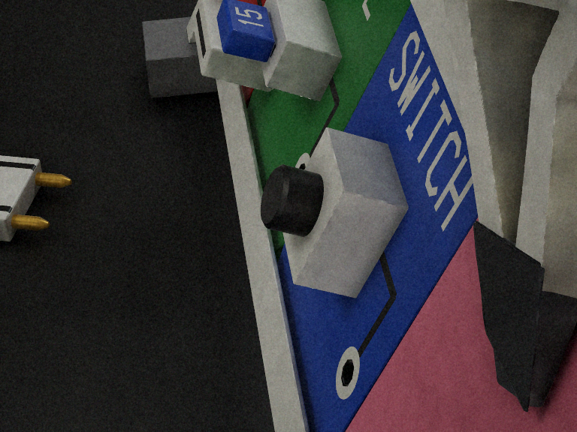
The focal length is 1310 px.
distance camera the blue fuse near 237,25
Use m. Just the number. 0.370
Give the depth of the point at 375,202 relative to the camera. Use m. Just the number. 0.304
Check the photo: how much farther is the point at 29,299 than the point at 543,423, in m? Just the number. 0.202
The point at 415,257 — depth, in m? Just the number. 0.297
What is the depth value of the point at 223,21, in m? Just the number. 0.375
